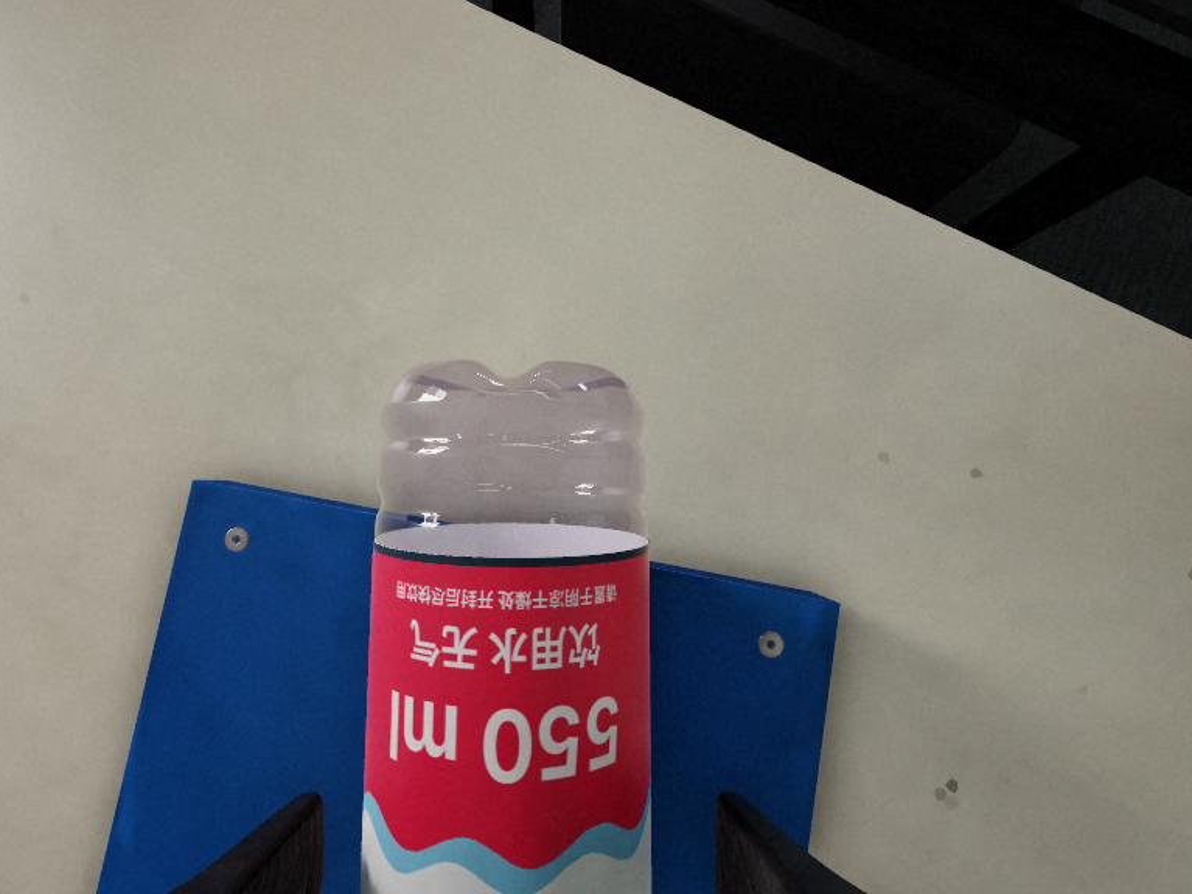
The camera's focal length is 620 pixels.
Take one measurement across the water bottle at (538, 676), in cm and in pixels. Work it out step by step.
Real span ~ 5.7 cm
Edge pixels: (368, 676), (649, 676)
Span in pixels = 649 - 368 = 281 px
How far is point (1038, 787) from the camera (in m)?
0.181
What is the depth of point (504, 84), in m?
0.222
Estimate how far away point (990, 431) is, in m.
0.197
